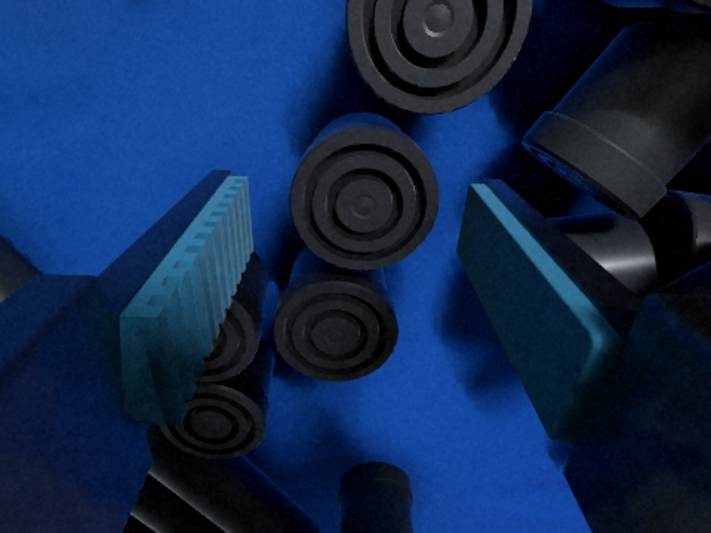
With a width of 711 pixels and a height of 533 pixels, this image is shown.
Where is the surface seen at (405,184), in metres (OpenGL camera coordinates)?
(0.010, 0.017, -0.089)

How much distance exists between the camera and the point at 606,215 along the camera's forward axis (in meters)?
0.113

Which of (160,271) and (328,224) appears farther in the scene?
(328,224)

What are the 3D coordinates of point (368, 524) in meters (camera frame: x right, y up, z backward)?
(0.004, -0.098, -0.160)

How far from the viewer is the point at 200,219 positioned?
0.206 feet

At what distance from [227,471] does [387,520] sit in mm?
64

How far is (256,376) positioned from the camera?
5.16 inches

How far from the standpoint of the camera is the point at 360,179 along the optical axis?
0.290 feet

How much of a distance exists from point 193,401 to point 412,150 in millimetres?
92

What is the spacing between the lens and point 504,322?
0.065 m

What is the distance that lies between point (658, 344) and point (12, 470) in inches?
2.05

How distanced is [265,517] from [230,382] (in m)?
0.081

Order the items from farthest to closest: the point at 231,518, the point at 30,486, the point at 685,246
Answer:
the point at 231,518 → the point at 685,246 → the point at 30,486

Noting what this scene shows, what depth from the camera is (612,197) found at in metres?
0.090

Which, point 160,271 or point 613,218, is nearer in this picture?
point 160,271

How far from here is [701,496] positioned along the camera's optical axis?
3.4cm

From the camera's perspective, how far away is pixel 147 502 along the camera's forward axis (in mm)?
155

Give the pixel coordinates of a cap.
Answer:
[374,179]
